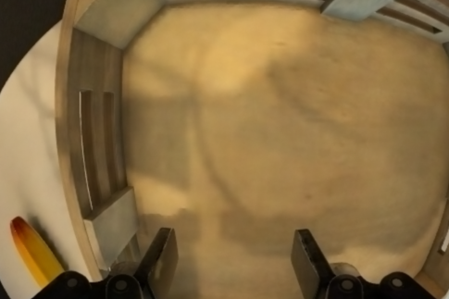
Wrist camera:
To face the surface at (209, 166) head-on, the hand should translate 1.4 centimetres to the left and 3.3 centimetres up.
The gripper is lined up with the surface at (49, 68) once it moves 14.6 centimetres to the left and 10.4 centimetres up.
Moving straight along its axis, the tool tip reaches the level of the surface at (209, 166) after 2.6 centimetres.
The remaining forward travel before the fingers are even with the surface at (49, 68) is 3.3 centimetres.
